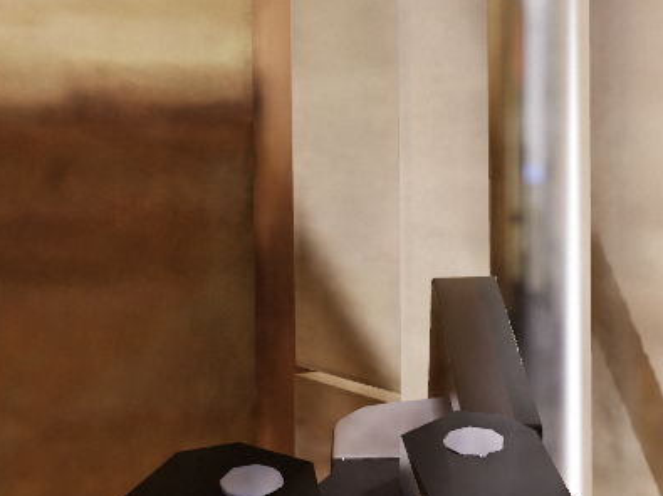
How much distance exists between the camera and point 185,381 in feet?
3.255

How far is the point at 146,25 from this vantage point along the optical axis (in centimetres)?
96.1

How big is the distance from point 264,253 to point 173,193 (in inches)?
2.84

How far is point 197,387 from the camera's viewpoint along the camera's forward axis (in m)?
0.996

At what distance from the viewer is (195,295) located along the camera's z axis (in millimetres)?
991

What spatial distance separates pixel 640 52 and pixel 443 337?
0.071 meters

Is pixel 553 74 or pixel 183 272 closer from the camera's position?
pixel 553 74

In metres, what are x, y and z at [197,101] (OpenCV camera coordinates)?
(-0.088, -0.096, 0.982)

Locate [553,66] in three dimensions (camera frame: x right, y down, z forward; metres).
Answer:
(0.025, -0.021, 0.170)

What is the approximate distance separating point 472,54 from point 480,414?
120 millimetres

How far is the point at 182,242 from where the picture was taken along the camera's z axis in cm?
98.4

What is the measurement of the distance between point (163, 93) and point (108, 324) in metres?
0.153

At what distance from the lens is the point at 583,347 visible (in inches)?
6.89

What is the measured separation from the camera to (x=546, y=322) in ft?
0.567

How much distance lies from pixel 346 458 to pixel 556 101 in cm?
5.7

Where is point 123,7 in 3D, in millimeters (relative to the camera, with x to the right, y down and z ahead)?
(-132, -153, 952)

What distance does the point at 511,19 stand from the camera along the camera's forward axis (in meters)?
0.171

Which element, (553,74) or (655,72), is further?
(655,72)

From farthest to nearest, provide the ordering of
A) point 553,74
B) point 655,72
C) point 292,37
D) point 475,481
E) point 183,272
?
1. point 183,272
2. point 292,37
3. point 655,72
4. point 553,74
5. point 475,481

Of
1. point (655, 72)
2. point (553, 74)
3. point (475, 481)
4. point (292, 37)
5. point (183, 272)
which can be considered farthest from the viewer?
point (183, 272)

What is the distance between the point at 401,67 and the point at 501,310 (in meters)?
0.109

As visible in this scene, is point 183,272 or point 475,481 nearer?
point 475,481

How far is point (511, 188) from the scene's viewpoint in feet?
0.568
